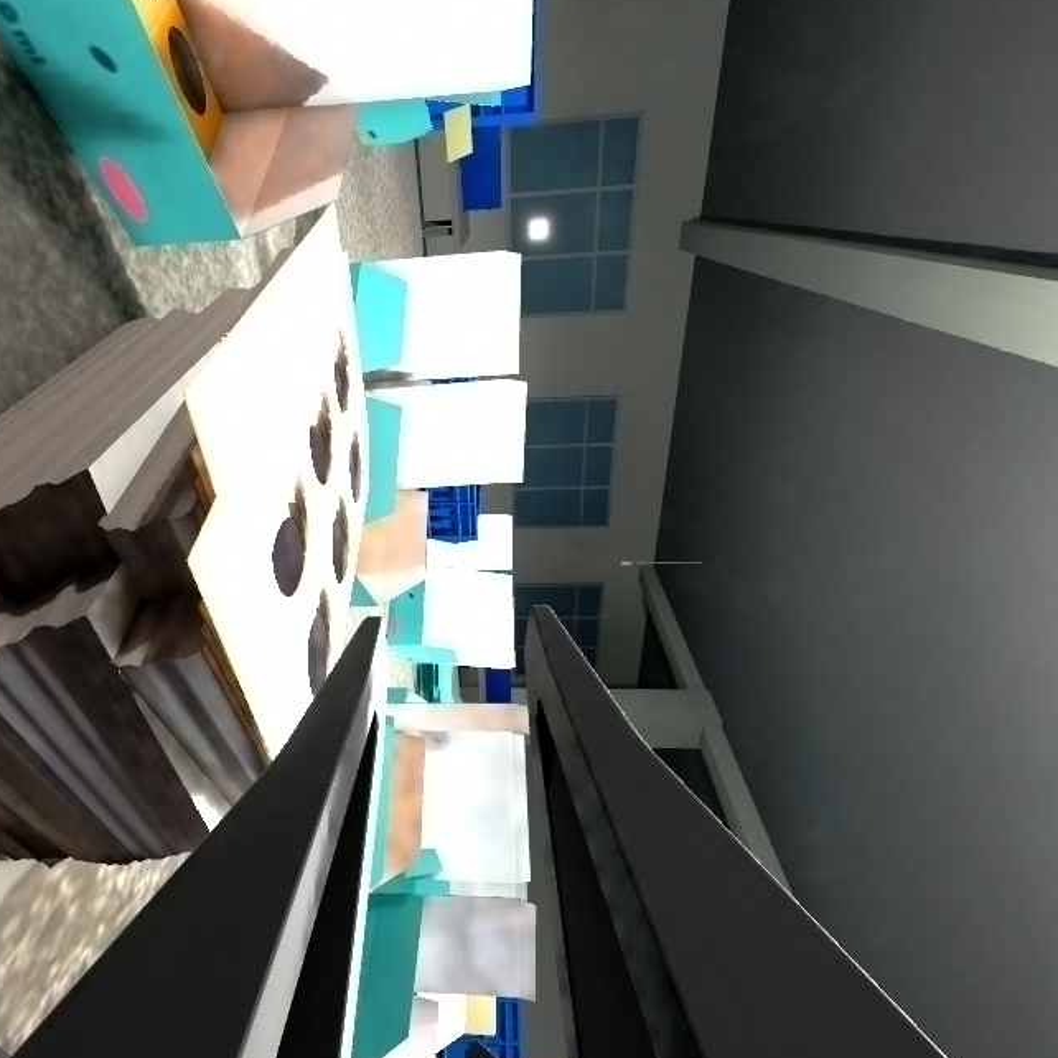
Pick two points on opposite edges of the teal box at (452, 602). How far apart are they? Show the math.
True span ≈ 21.4 cm
Edge pixels: (449, 664), (456, 548)
Span in pixels = sqrt((456 - 449)^2 + (664 - 548)^2) = 116 px
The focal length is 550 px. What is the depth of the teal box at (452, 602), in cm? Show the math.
Depth = focal length * true span / span in pixels = 550 * 21.4 / 116 = 101.5 cm
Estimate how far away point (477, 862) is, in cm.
73.8
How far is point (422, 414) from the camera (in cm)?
54.1
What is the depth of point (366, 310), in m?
0.538
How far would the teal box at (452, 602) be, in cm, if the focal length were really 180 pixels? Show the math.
Depth = focal length * true span / span in pixels = 180 * 21.4 / 116 = 33.2 cm
